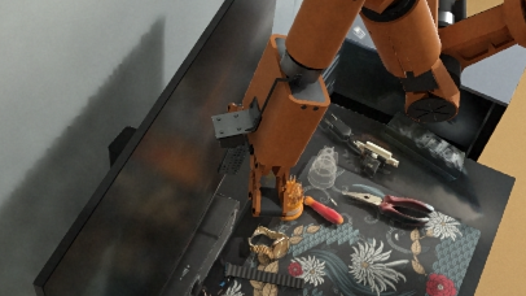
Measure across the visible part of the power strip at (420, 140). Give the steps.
Real size ≈ 16.8 cm
Edges: (390, 121), (462, 167)
Size in pixels = √((462 − 390)² + (167 − 121)²) = 85 px
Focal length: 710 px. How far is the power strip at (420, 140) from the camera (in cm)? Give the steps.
Distance from the camera = focal length × real size ÷ size in pixels = 710 × 16.8 ÷ 85 = 140.3 cm
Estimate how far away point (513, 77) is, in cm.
136.9
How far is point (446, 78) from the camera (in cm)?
75.0
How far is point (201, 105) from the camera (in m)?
0.883
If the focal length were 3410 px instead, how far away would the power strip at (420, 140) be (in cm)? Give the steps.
Distance from the camera = focal length × real size ÷ size in pixels = 3410 × 16.8 ÷ 85 = 674.0 cm
